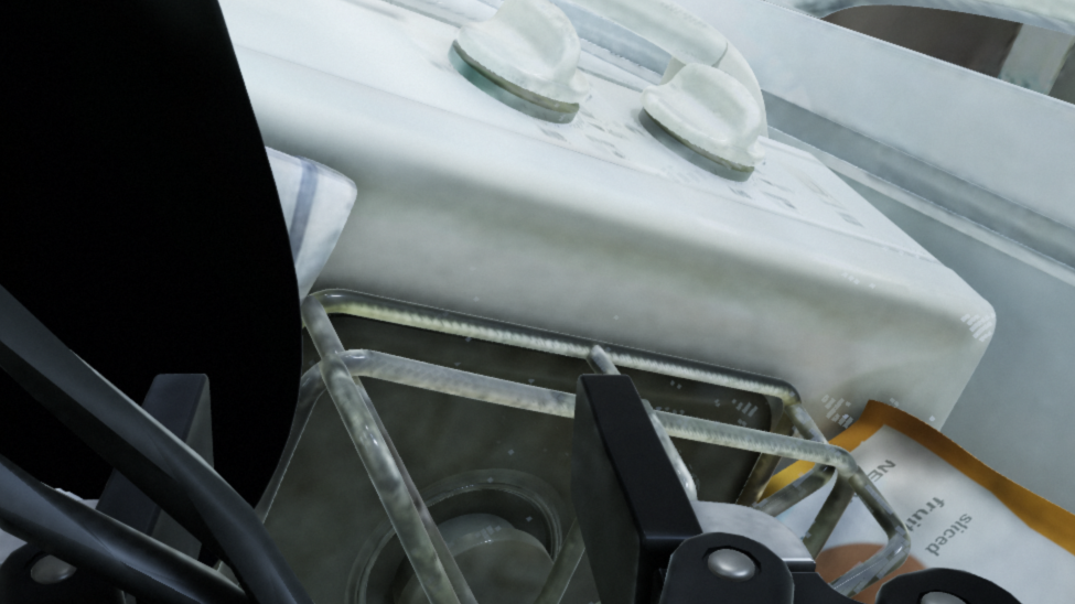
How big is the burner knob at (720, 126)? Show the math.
Actual size ≈ 5.1 cm
Edges: (664, 84), (765, 160)
Size in pixels = √((765 − 664)² + (160 − 84)²) = 126 px
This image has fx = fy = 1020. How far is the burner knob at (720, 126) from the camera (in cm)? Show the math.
Depth = focal length × actual size ÷ size in pixels = 1020 × 5.1 ÷ 126 = 41.3 cm
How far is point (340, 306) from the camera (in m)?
0.29
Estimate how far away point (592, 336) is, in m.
0.35
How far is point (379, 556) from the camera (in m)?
0.36
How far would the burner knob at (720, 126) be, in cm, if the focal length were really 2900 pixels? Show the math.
Depth = focal length × actual size ÷ size in pixels = 2900 × 5.1 ÷ 126 = 117.4 cm
